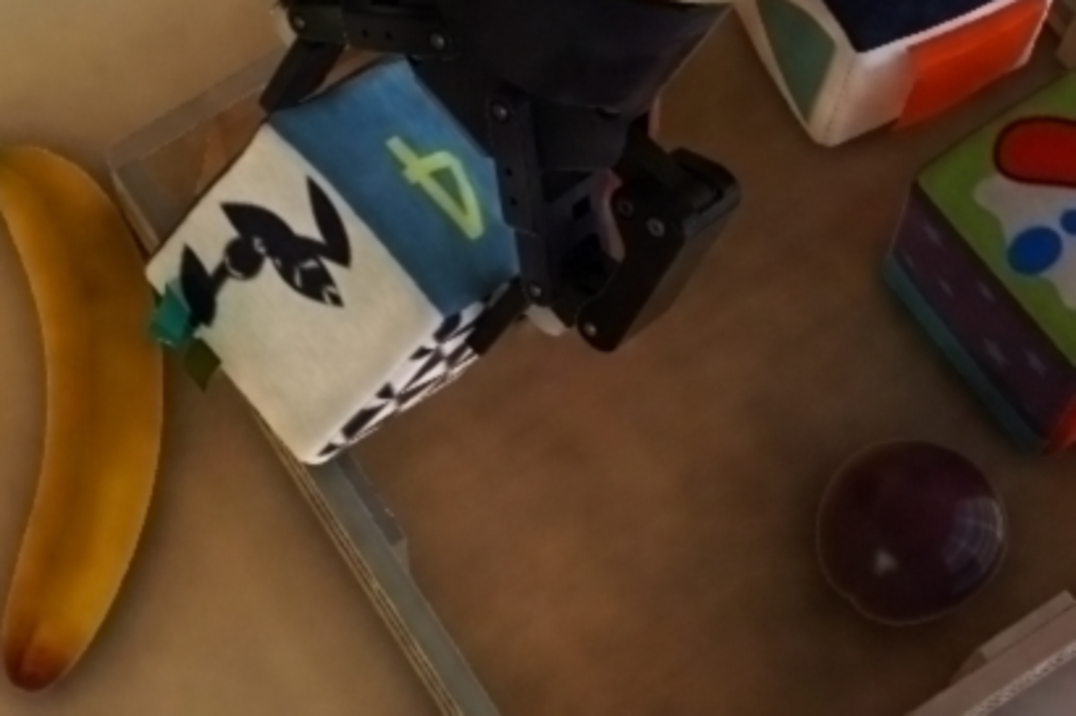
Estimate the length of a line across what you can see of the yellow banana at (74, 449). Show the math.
Actual size ≈ 15.6 cm
Edges: (33, 146), (98, 626)
Size in pixels = √((98 − 33)² + (626 − 146)²) = 484 px
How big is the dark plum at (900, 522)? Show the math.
Actual size ≈ 5.3 cm
Edges: (842, 464), (973, 595)
Size in pixels = √((973 − 842)² + (595 − 464)²) = 185 px
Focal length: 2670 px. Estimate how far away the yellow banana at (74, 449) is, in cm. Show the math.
Depth = focal length × actual size ÷ size in pixels = 2670 × 15.6 ÷ 484 = 86.1 cm
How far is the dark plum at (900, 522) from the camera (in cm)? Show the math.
Depth = focal length × actual size ÷ size in pixels = 2670 × 5.3 ÷ 185 = 76.5 cm
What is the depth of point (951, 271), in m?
0.79
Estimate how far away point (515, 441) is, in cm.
83.8
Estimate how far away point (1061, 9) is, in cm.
87.1
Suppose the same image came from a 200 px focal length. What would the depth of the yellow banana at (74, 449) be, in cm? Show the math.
Depth = focal length × actual size ÷ size in pixels = 200 × 15.6 ÷ 484 = 6.4 cm
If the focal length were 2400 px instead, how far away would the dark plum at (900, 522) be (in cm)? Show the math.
Depth = focal length × actual size ÷ size in pixels = 2400 × 5.3 ÷ 185 = 68.8 cm
